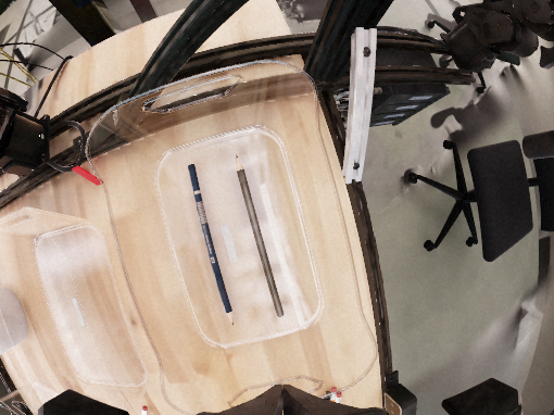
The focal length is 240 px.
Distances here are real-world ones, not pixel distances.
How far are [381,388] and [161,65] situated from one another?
0.442 meters

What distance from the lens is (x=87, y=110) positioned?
21.3 cm

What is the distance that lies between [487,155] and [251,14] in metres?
0.997

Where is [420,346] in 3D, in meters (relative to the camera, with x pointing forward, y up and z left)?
(1.176, -0.857, -0.915)

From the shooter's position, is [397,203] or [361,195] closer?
[361,195]

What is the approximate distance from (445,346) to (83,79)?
2054 mm

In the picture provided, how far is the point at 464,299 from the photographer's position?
1.215 meters

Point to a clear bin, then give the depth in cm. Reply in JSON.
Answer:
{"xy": [136, 149], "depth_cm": 19.2}

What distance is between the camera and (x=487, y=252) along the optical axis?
734 mm

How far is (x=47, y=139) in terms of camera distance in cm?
18.8

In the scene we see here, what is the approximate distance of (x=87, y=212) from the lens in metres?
0.229

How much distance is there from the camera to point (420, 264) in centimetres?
118.1

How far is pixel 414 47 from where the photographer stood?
268 millimetres

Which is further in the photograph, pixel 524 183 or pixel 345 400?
pixel 524 183

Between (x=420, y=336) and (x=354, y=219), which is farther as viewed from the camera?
(x=420, y=336)

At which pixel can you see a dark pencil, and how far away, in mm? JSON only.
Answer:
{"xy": [208, 242], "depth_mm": 232}

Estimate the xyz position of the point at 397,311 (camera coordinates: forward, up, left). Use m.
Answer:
(1.161, -0.569, -0.673)

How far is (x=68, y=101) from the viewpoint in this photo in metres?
0.227

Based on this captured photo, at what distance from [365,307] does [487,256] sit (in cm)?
91.1
